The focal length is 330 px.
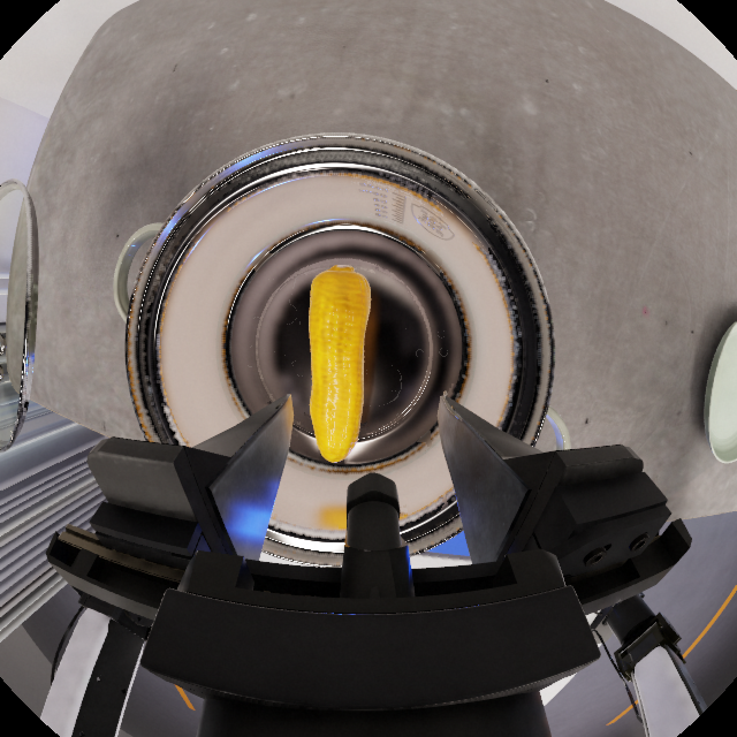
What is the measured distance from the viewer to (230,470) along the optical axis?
2.97 inches

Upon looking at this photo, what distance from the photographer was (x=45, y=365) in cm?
32.7

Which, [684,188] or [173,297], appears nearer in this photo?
[173,297]

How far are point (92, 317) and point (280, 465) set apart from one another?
37.7cm

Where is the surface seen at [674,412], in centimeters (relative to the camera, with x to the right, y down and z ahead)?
(35.2, 5.1, 26.4)

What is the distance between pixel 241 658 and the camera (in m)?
0.02

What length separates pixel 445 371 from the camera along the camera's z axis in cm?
23.4

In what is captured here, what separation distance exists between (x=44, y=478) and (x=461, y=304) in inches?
59.35

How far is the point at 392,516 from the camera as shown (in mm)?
48

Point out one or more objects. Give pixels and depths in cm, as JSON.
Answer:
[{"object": "corn cob", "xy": [335, 334], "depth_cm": 19.4}]

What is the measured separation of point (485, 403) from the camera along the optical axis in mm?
188

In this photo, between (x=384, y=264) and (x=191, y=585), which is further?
(x=384, y=264)

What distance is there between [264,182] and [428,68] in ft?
0.83

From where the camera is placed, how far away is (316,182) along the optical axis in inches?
6.26

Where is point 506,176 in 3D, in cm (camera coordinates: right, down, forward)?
(12.6, -17.5, 25.0)

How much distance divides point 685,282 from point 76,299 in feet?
2.43

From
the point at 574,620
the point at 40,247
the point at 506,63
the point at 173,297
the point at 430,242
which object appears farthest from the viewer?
the point at 40,247

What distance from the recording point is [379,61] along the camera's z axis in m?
0.24
